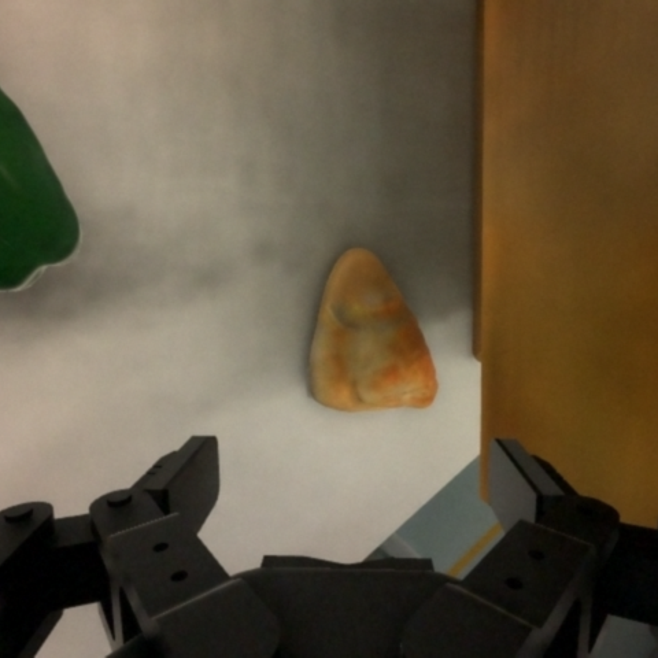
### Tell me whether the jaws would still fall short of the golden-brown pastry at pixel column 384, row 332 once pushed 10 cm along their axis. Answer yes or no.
yes

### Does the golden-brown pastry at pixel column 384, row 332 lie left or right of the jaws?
Right.

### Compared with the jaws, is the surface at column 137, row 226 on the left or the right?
Left, as far as I can tell.

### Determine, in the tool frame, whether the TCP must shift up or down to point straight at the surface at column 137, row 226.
Move the gripper up.

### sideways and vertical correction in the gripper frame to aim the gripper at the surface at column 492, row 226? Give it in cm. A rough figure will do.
It's 6 cm right and 8 cm up.

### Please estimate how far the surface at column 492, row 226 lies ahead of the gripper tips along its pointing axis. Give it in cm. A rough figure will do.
Around 5 cm forward.

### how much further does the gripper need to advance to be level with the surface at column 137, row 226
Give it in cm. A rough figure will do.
The surface at column 137, row 226: 12 cm.

